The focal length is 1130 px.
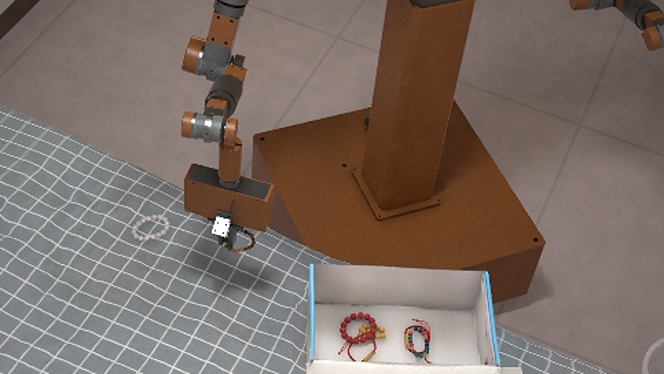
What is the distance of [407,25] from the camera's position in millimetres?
2315

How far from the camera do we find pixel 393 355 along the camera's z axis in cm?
215.8

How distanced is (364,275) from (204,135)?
0.46 meters

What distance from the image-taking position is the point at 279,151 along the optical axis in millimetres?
2848

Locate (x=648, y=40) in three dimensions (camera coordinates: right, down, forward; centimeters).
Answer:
(61.9, -28.7, 220.4)

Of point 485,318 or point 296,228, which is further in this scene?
point 296,228

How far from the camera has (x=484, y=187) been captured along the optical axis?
111.17 inches

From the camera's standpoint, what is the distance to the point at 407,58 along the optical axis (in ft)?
7.75

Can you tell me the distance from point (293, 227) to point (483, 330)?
70.1 centimetres

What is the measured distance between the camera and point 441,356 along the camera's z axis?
2164 mm

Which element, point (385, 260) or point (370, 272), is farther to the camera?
point (385, 260)

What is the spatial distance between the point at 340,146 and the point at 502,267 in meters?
0.52

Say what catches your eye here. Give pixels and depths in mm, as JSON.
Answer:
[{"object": "red bead bracelet", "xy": [370, 319], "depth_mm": 2190}]

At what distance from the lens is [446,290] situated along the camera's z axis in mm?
2217

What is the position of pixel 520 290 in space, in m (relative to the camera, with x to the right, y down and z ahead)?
(0.477, 0.263, 2.844)

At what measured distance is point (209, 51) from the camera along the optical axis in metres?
2.18

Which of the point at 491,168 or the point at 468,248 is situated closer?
the point at 468,248

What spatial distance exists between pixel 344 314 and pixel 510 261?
64.5 cm
